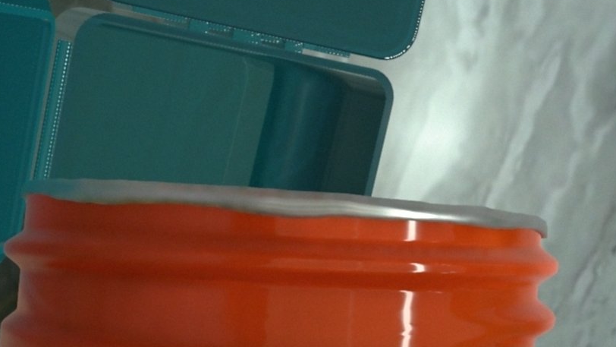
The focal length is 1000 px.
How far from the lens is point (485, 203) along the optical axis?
15.2cm

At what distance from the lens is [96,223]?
0.06m

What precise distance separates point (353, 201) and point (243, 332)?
1.0cm

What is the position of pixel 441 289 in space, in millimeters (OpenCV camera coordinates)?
(8, 7, 63)

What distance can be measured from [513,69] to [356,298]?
0.313 feet

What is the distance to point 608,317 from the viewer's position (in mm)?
165

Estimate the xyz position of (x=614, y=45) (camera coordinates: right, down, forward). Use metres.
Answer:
(0.047, -0.020, 0.155)

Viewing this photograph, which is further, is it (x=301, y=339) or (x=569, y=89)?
(x=569, y=89)

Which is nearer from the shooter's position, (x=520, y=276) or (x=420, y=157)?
(x=520, y=276)

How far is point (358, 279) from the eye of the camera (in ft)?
0.20

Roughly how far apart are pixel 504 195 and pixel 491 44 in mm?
23

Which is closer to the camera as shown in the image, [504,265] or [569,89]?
[504,265]

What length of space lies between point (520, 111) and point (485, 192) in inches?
0.52

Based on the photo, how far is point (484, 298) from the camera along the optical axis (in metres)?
0.07

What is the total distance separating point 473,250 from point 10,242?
0.107ft

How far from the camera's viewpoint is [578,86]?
0.506ft

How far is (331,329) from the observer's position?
0.199 ft

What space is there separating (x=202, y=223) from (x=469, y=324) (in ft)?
0.06

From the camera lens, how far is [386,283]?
0.06 metres

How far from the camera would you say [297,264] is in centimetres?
5.9

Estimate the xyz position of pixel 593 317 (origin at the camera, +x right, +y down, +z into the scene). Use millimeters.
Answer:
(46, 23, 164)
